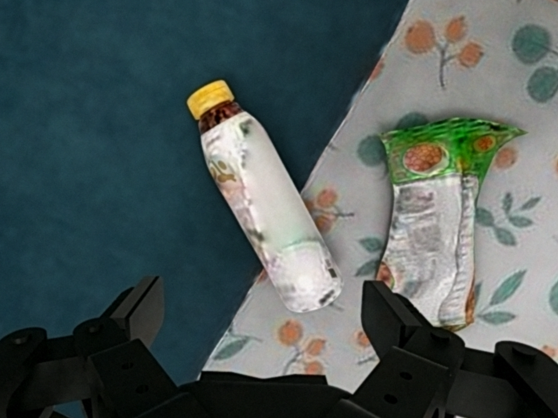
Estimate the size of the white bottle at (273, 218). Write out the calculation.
True span ~ 19.5 cm
Endpoints: (214, 106), (320, 307)
Span in the image = sqrt((320 - 214)**2 + (307 - 106)**2) = 227 px
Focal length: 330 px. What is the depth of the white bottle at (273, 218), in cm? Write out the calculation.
Distance = focal length * true span / span in the image = 330 * 19.5 / 227 = 28.3 cm
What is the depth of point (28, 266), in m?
0.368
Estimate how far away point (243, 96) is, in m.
0.323
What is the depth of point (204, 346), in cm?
37.1
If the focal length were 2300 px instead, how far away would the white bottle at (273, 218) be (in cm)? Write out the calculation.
Distance = focal length * true span / span in the image = 2300 * 19.5 / 227 = 197.6 cm
